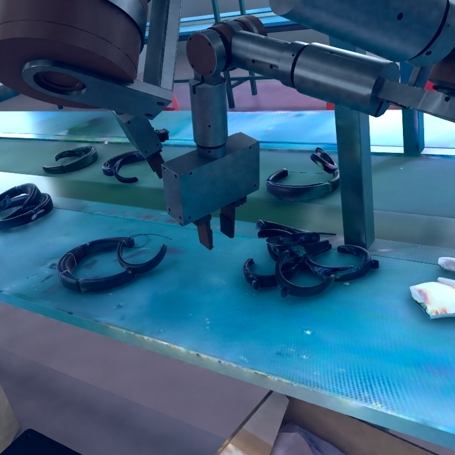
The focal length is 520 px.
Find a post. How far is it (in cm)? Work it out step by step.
Pixel: (350, 162)
Edges: (339, 178), (372, 175)
Span in pixels = √((372 - 339)² + (178 - 175)²) = 33 px
Actual span ≈ 5.5 cm
Distance = focal length × actual span / span in pixels = 520 × 5.5 / 33 = 86.7 cm
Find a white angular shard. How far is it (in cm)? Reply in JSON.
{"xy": [432, 301], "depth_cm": 67.3}
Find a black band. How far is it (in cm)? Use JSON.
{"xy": [91, 155], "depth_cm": 152.2}
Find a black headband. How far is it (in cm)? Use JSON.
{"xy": [65, 280], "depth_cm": 88.9}
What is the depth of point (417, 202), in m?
0.984
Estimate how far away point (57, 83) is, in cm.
30.4
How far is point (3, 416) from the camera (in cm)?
158.4
